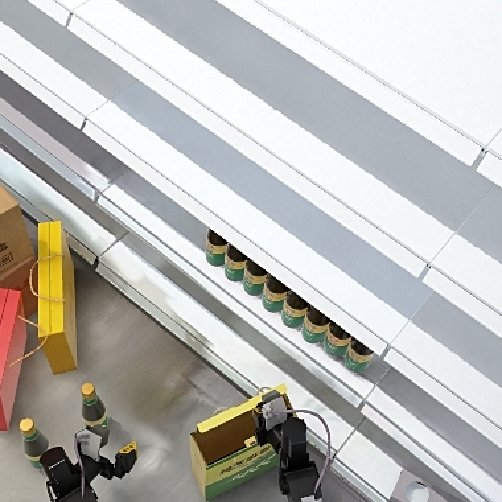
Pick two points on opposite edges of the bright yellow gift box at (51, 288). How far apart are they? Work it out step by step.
Actual span ≈ 43.1 cm
Edges: (48, 222), (56, 375)
Apparent span = √((56 − 48)² + (375 − 222)²) = 153 px
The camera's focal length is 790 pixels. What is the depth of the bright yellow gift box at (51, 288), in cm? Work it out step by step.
Depth = focal length × actual span / apparent span = 790 × 43.1 / 153 = 222.5 cm
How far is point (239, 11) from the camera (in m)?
1.24
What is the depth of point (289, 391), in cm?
217.6
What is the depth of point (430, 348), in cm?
163.5
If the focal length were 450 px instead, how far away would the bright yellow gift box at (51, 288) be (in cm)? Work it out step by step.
Depth = focal length × actual span / apparent span = 450 × 43.1 / 153 = 126.8 cm
